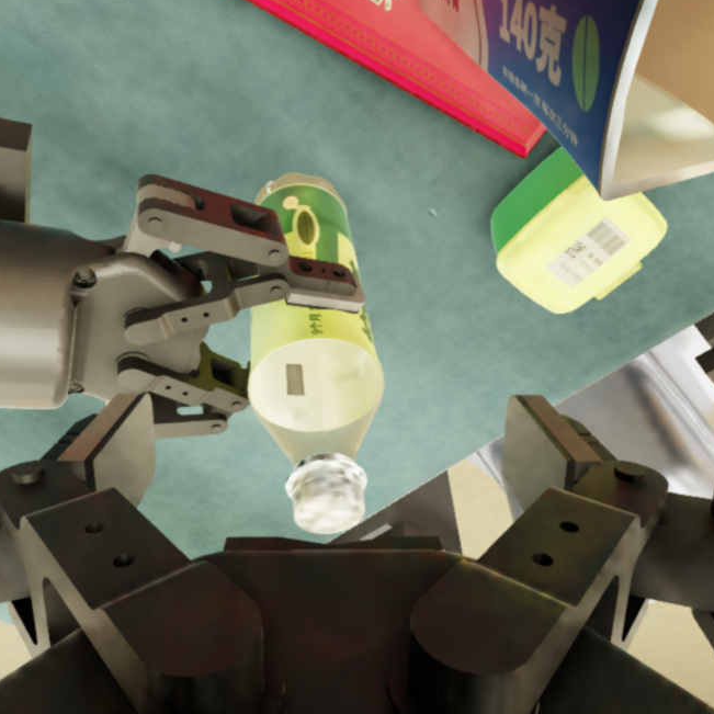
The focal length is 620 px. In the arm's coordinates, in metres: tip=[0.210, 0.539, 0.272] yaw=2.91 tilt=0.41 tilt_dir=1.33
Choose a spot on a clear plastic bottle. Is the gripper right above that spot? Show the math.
Clear plastic bottle: at (336, 366)
Spot straight below the gripper: (330, 78)
Gap right in the picture ≈ 0.003 m
Gap up in the picture ≈ -0.056 m
Picture right, in the arm's axes = (cos(yaw), sin(yaw)) = (cos(2.91), sin(2.91)) = (-0.973, 0.230)
Picture up, in the arm's axes = (-sin(yaw), cos(yaw)) = (-0.230, -0.973)
Move = gap right × picture right + gap up × picture up = 0.003 × (-0.973, 0.230) + (-0.056) × (-0.230, -0.973) = (0.010, 0.055) m
Goal = tip + move = (0.210, 0.539) + (0.010, 0.055) = (0.220, 0.594) m
Length of the move = √(0.010² + 0.055²) = 0.056 m
Lined up (within 0.02 m)? 0.056 ≥ 0.02, so no
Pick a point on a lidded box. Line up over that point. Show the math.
Lidded box: at (557, 230)
Spot straight below the gripper: (330, 78)
Gap right in the picture ≈ 0.134 m
Gap up in the picture ≈ -0.065 m
Picture right, in the arm's axes = (cos(yaw), sin(yaw)) = (cos(2.91), sin(2.91)) = (-0.973, 0.230)
Picture up, in the arm's axes = (-sin(yaw), cos(yaw)) = (-0.230, -0.973)
Move = gap right × picture right + gap up × picture up = 0.134 × (-0.973, 0.230) + (-0.065) × (-0.230, -0.973) = (-0.115, 0.094) m
Goal = tip + move = (0.210, 0.539) + (-0.115, 0.094) = (0.095, 0.633) m
Length of the move = √((-0.115)² + 0.094²) = 0.149 m
Lined up to begin with (within 0.02 m)? 0.149 ≥ 0.02, so no
